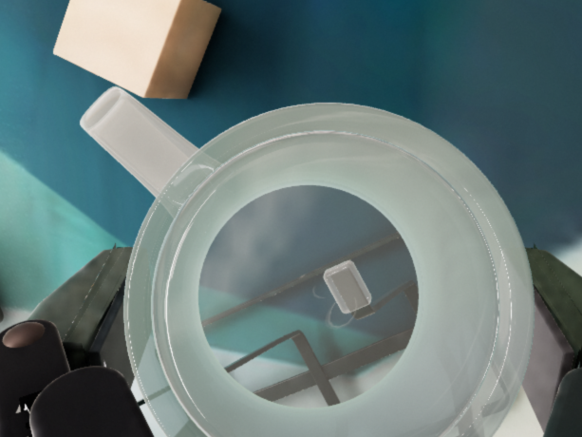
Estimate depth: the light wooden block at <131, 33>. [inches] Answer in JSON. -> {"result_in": 13.4}
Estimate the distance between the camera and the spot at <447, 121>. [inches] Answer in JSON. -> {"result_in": 14.5}
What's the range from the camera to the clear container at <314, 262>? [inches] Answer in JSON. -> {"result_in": 4.4}
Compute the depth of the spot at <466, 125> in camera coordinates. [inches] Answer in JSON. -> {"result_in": 14.4}
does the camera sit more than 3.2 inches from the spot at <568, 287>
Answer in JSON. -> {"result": true}
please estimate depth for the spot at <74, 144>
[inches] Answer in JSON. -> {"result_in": 16.8}
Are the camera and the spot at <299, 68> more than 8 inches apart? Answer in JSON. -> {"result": true}
